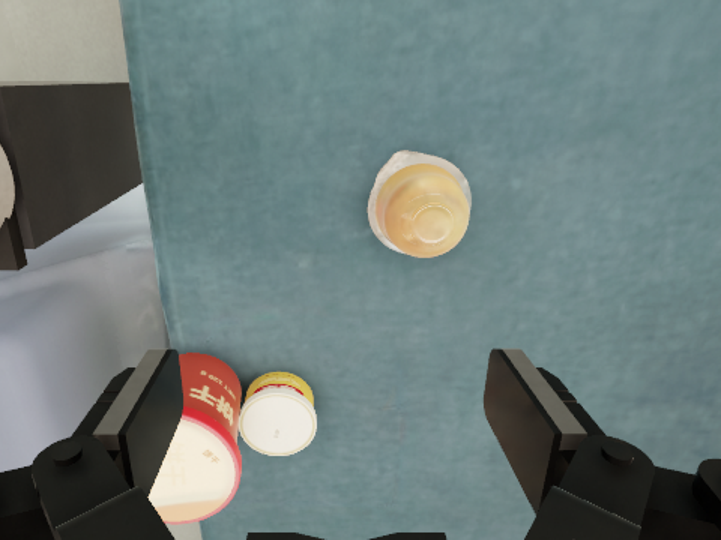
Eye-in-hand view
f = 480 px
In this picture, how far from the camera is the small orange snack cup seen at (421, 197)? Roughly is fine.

~0.38 metres

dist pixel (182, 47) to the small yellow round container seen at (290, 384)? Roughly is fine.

~0.31 metres

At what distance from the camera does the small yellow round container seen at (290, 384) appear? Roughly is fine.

~0.47 metres

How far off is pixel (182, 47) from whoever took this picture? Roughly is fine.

~0.37 metres

